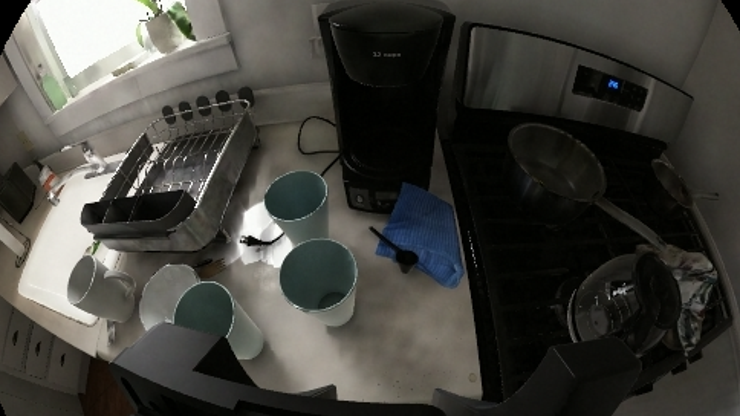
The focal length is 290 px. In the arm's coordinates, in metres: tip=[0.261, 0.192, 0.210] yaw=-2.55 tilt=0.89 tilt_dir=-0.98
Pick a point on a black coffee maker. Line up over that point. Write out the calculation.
Black coffee maker: pixel (367, 74)
Where the gripper would land: (383, 395)
Offset right in the picture ≈ -0.036 m
Offset up in the picture ≈ 0.360 m
Picture right, in the arm's axes = (cos(yaw), sin(yaw)) = (cos(-2.55), sin(-2.55)) = (-0.830, -0.558)
Picture up, in the arm's axes = (-sin(yaw), cos(yaw)) = (0.558, -0.830)
Move = offset right × picture right + offset up × picture up = -0.036 × (-0.830, -0.558) + 0.360 × (0.558, -0.830) = (0.231, -0.279) m
Target = tip + move = (0.261, 0.192) + (0.231, -0.279) = (0.492, -0.087) m
Distance to move = √(0.231² + (-0.279)²) = 0.362 m
Already lined up (within 0.02 m)? 0.362 ≥ 0.02, so no
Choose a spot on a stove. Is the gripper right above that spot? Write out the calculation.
Stove: pixel (503, 335)
Where the gripper would land: (383, 395)
Offset right in the picture ≈ 0.160 m
Offset up in the picture ≈ 0.077 m
Picture right, in the arm's axes = (cos(yaw), sin(yaw)) = (cos(-2.55), sin(-2.55)) = (-0.830, -0.558)
Picture up, in the arm's axes = (-sin(yaw), cos(yaw)) = (0.558, -0.830)
Move = offset right × picture right + offset up × picture up = 0.160 × (-0.830, -0.558) + 0.077 × (0.558, -0.830) = (-0.090, -0.153) m
Target = tip + move = (0.261, 0.192) + (-0.090, -0.153) = (0.171, 0.039) m
Distance to move = √((-0.090)² + (-0.153)²) = 0.178 m
Lined up (within 0.02 m)? 0.178 ≥ 0.02, so no
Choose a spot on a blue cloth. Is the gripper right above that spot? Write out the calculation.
Blue cloth: pixel (436, 227)
Where the gripper would land: (383, 395)
Offset right in the picture ≈ 0.080 m
Offset up in the picture ≈ 0.277 m
Picture right, in the arm's axes = (cos(yaw), sin(yaw)) = (cos(-2.55), sin(-2.55)) = (-0.830, -0.558)
Picture up, in the arm's axes = (-sin(yaw), cos(yaw)) = (0.558, -0.830)
Move = offset right × picture right + offset up × picture up = 0.080 × (-0.830, -0.558) + 0.277 × (0.558, -0.830) = (0.088, -0.275) m
Target = tip + move = (0.261, 0.192) + (0.088, -0.275) = (0.349, -0.083) m
Distance to move = √(0.088² + (-0.275)²) = 0.289 m
Lined up (within 0.02 m)? 0.289 ≥ 0.02, so no
